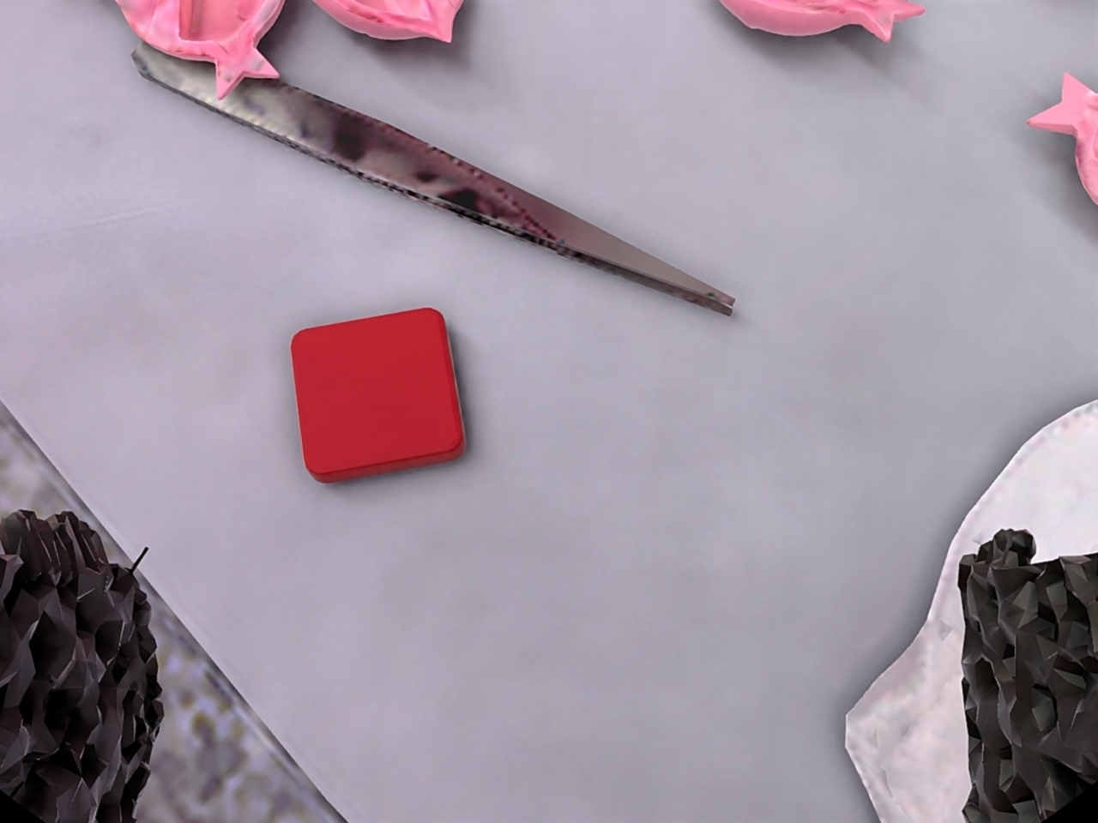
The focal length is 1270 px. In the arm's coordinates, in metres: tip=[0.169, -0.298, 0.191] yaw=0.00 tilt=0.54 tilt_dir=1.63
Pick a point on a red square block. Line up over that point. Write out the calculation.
Red square block: at (392, 384)
Spot straight below the gripper: (573, 765)
Error right in the image ~ -0.029 m
Error up in the image ~ 0.058 m
Image right, in the arm's axes = (cos(yaw), sin(yaw)) = (cos(0.00), sin(0.00)) = (1.000, 0.000)
Image up, in the arm's axes = (-sin(yaw), cos(yaw)) = (0.000, 1.000)
Move = error right * image right + error up * image up = -0.029 * (1.000, 0.000) + 0.058 * (0.000, 1.000) = (-0.029, 0.058) m
Target = tip + move = (0.169, -0.298) + (-0.029, 0.058) = (0.140, -0.240) m
Distance to move = sqrt((-0.029)**2 + 0.058**2) = 0.065 m
Lined up to begin with (within 0.02 m)? 0.065 >= 0.02, so no
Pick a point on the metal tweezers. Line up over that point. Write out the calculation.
Metal tweezers: at (485, 201)
Spot straight below the gripper: (573, 765)
Error right in the image ~ -0.014 m
Error up in the image ~ 0.091 m
Image right, in the arm's axes = (cos(yaw), sin(yaw)) = (cos(0.00), sin(0.00)) = (1.000, 0.000)
Image up, in the arm's axes = (-sin(yaw), cos(yaw)) = (0.000, 1.000)
Move = error right * image right + error up * image up = -0.014 * (1.000, 0.000) + 0.091 * (0.000, 1.000) = (-0.014, 0.091) m
Target = tip + move = (0.169, -0.298) + (-0.014, 0.091) = (0.155, -0.207) m
Distance to move = sqrt((-0.014)**2 + 0.091**2) = 0.092 m
Lined up to begin with (within 0.02 m)? 0.092 >= 0.02, so no
